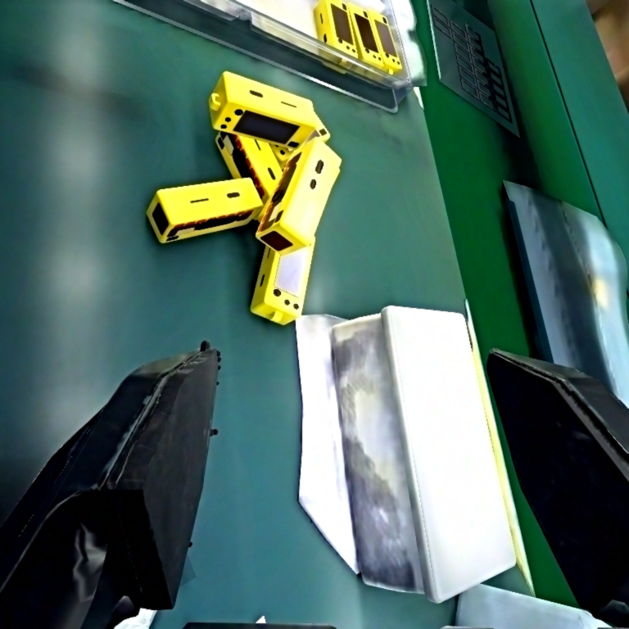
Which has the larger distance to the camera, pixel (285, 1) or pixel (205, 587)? pixel (285, 1)
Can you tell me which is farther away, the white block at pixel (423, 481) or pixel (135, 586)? white block at pixel (423, 481)
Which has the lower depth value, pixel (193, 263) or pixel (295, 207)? pixel (295, 207)
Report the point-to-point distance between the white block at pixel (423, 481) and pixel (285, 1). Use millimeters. 392
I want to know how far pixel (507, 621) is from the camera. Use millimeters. 247
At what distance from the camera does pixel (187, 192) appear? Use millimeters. 224
